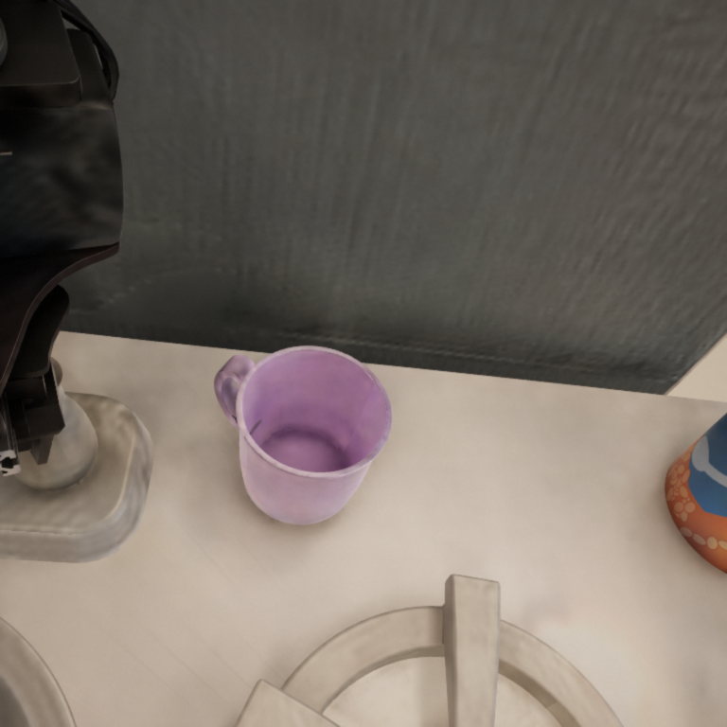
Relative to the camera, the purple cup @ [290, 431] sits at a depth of 27 centimetres.
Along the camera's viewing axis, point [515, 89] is 26 centimetres out.
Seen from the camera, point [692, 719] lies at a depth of 24 centimetres.
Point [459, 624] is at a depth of 22 centimetres.
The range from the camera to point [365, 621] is 23 centimetres.
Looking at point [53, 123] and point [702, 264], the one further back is point [702, 264].
